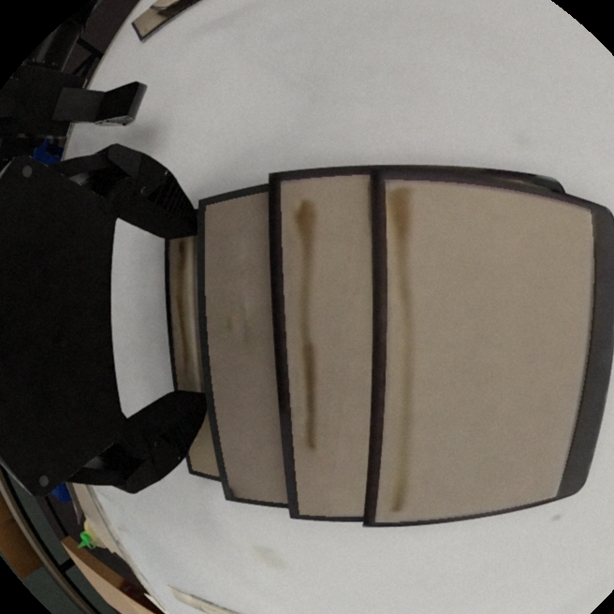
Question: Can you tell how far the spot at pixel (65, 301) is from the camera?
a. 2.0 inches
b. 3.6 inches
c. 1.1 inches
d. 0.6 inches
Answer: a

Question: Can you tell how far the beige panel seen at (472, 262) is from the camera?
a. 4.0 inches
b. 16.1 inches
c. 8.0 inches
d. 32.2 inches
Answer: a

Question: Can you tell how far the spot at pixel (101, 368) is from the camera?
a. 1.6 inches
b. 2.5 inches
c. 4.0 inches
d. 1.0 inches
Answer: b

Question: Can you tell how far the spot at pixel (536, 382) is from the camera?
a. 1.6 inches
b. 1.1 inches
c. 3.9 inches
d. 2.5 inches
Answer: c

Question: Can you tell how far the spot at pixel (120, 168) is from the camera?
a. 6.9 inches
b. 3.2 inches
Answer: b

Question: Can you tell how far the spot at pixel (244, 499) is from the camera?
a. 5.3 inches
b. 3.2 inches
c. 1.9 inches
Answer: a

